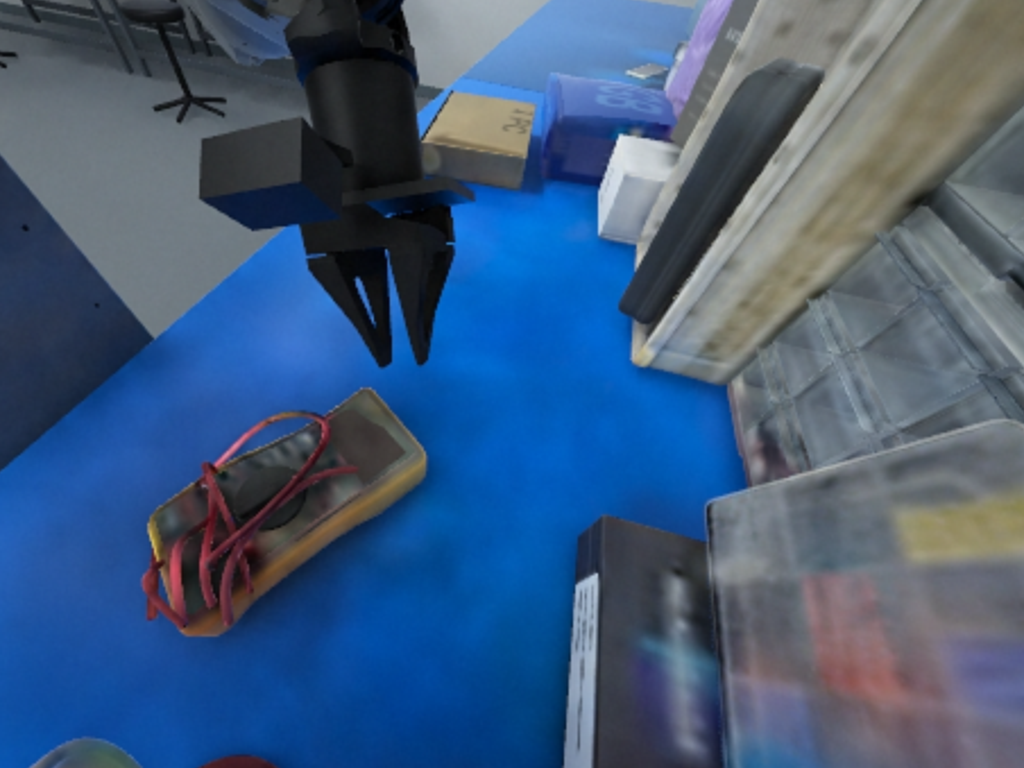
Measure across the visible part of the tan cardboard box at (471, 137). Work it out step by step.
Physical size ~ 16.5 cm
Edge pixels: (426, 130), (527, 147)
Size in pixels = sqrt((527 - 426)**2 + (147 - 130)**2) = 102 px
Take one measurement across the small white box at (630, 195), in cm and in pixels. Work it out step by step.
Physical size ~ 15.0 cm
Edge pixels: (614, 240), (651, 140)
Size in pixels = sqrt((651 - 614)**2 + (240 - 140)**2) = 107 px
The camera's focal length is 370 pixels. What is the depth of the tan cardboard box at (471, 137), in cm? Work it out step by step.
Distance = focal length * physical size / size in pixels = 370 * 16.5 / 102 = 59.9 cm
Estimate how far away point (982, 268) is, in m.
0.188
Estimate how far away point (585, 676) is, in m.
0.206
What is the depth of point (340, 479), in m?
0.254
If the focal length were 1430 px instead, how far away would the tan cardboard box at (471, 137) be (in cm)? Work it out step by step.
Distance = focal length * physical size / size in pixels = 1430 * 16.5 / 102 = 231.3 cm
